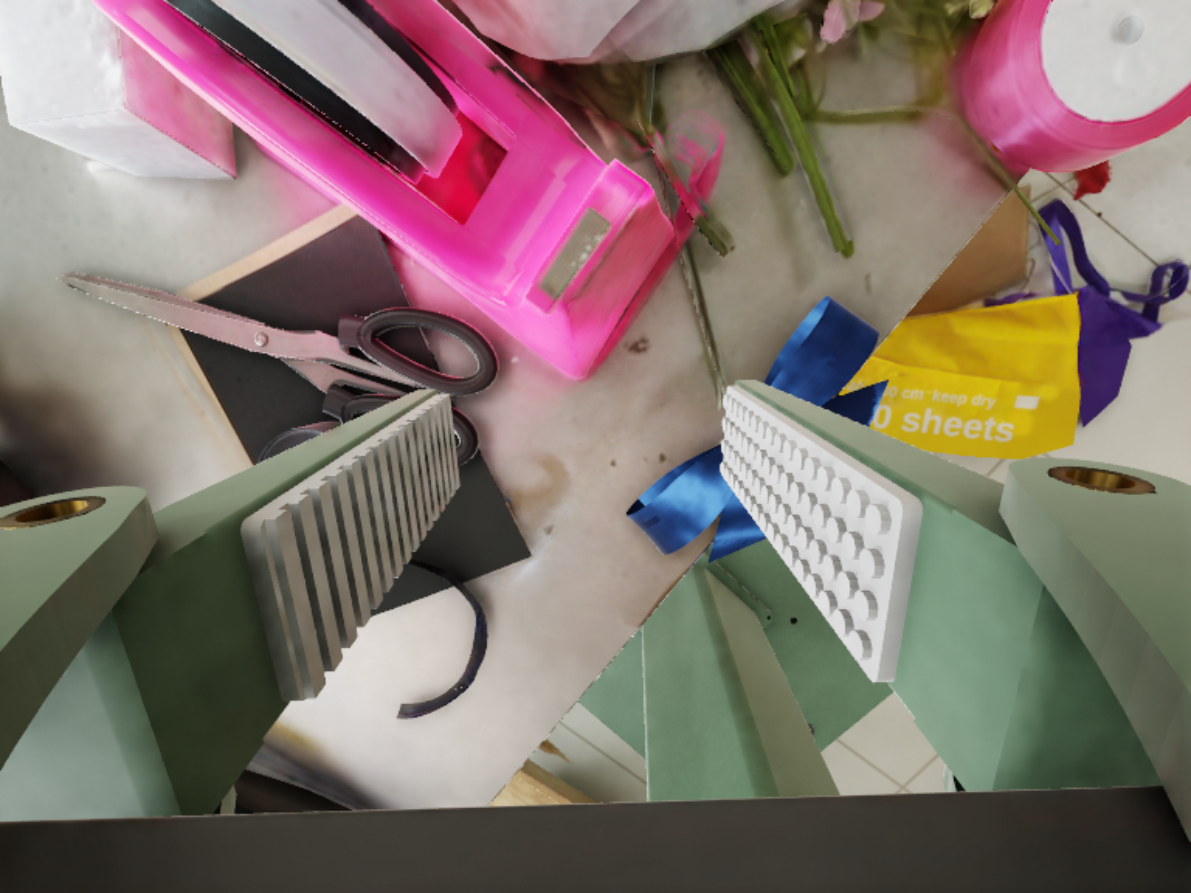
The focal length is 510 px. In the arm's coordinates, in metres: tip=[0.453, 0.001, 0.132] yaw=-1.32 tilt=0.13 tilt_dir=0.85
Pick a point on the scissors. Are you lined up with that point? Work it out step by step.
Scissors: at (306, 360)
Where the gripper would land: (609, 391)
Error right in the image ≈ -0.142 m
Error up in the image ≈ 0.019 m
Image right, in the arm's axes = (cos(yaw), sin(yaw)) = (cos(-1.32), sin(-1.32)) = (0.248, -0.969)
Image up, in the arm's axes = (-sin(yaw), cos(yaw)) = (0.969, 0.248)
Move = error right × image right + error up × image up = -0.142 × (0.248, -0.969) + 0.019 × (0.969, 0.248) = (-0.017, 0.142) m
Target = tip + move = (0.453, 0.001) + (-0.017, 0.142) = (0.436, 0.143) m
Length of the move = √((-0.017)² + 0.142²) = 0.143 m
Lined up (within 0.02 m)? 0.143 ≥ 0.02, so no
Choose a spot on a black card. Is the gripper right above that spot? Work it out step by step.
Black card: at (290, 275)
Where the gripper would land: (609, 391)
Error right in the image ≈ -0.146 m
Error up in the image ≈ 0.058 m
Image right, in the arm's axes = (cos(yaw), sin(yaw)) = (cos(-1.32), sin(-1.32)) = (0.248, -0.969)
Image up, in the arm's axes = (-sin(yaw), cos(yaw)) = (0.969, 0.248)
Move = error right × image right + error up × image up = -0.146 × (0.248, -0.969) + 0.058 × (0.969, 0.248) = (0.020, 0.156) m
Target = tip + move = (0.453, 0.001) + (0.020, 0.156) = (0.473, 0.157) m
Length of the move = √(0.020² + 0.156²) = 0.157 m
Lined up (within 0.02 m)? 0.157 ≥ 0.02, so no
